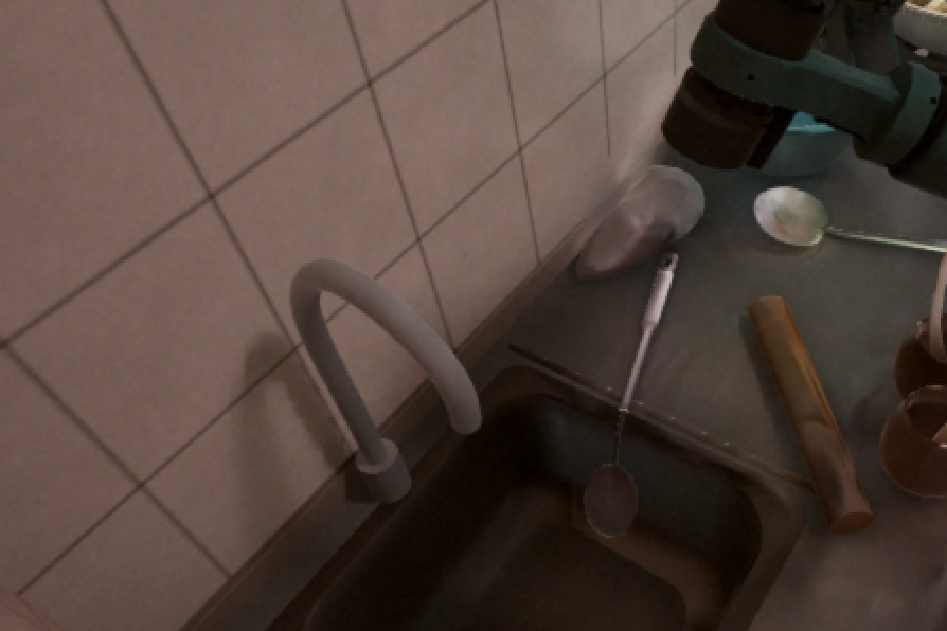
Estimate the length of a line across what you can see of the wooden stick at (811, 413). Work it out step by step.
Actual size ≈ 4.1 cm
Edges: (788, 423), (829, 406)
Size in the image = √((829 − 788)² + (423 − 406)²) = 44 px
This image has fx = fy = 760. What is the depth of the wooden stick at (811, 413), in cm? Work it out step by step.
Depth = focal length × actual size ÷ size in the image = 760 × 4.1 ÷ 44 = 70.8 cm
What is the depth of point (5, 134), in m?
0.413
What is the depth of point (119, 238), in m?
0.487
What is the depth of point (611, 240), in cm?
91.3
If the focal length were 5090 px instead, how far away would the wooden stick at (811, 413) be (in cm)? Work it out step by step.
Depth = focal length × actual size ÷ size in the image = 5090 × 4.1 ÷ 44 = 474.3 cm
